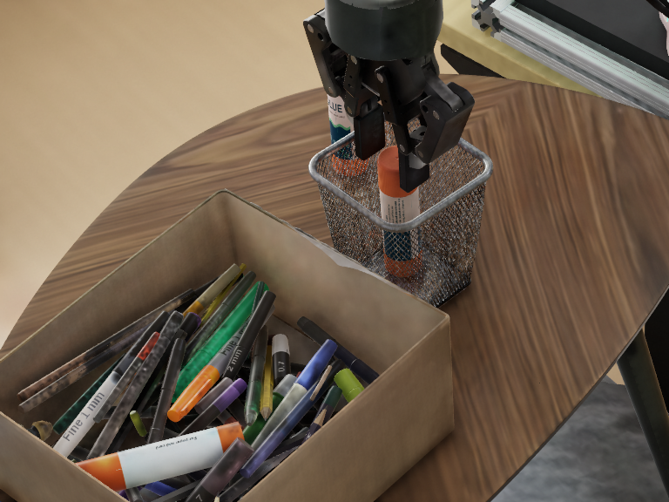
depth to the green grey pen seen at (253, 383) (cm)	141
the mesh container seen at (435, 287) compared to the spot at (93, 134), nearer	mesh container seen at (435, 287)
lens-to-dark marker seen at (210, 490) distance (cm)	135
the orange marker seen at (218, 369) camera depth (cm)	142
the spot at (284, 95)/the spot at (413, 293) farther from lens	spot at (284, 95)
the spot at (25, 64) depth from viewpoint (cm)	316
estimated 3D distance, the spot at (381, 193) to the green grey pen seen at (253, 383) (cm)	17
